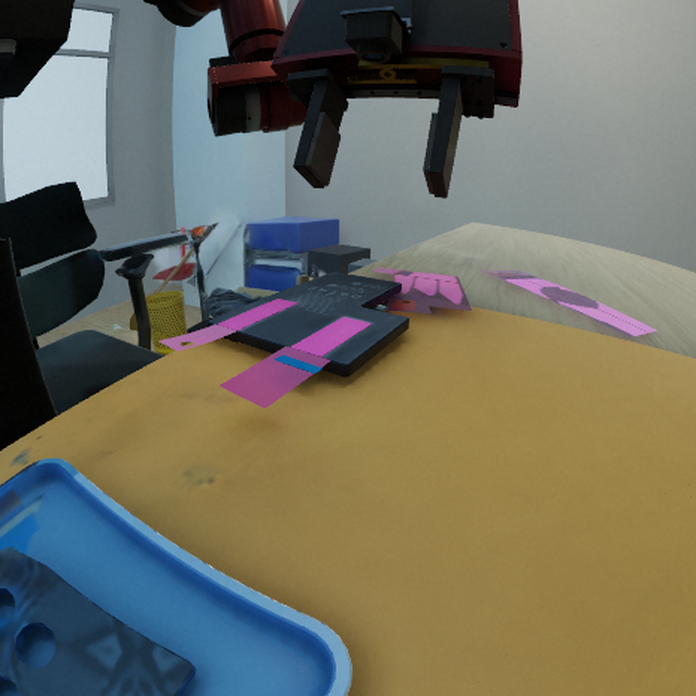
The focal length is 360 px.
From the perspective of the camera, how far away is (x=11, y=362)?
0.773 ft

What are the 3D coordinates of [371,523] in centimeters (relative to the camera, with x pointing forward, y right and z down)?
(6.1, 0.4, 3.2)

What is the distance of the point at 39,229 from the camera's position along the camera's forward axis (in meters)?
0.682

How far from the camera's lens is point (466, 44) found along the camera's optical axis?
139 millimetres

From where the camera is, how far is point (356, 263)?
1.385m

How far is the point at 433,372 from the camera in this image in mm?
114

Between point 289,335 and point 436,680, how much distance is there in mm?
106

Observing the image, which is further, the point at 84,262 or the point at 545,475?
the point at 84,262

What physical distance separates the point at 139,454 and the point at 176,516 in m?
0.023

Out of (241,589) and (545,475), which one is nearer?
(241,589)

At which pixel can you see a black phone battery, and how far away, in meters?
[356, 330], 0.125 meters

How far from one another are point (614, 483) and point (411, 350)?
0.081 metres

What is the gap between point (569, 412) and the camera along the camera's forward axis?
0.303 feet

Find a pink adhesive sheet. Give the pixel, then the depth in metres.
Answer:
(562, 293), 0.219 metres

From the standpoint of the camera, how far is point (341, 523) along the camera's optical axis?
0.199ft

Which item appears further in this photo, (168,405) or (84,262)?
(84,262)

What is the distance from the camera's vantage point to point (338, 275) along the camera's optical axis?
0.193m

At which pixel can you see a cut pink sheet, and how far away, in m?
[412,283], 0.206 m

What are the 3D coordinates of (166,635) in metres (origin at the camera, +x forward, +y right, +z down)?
(0.034, -0.024, 0.038)

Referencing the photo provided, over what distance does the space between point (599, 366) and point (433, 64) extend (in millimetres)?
168
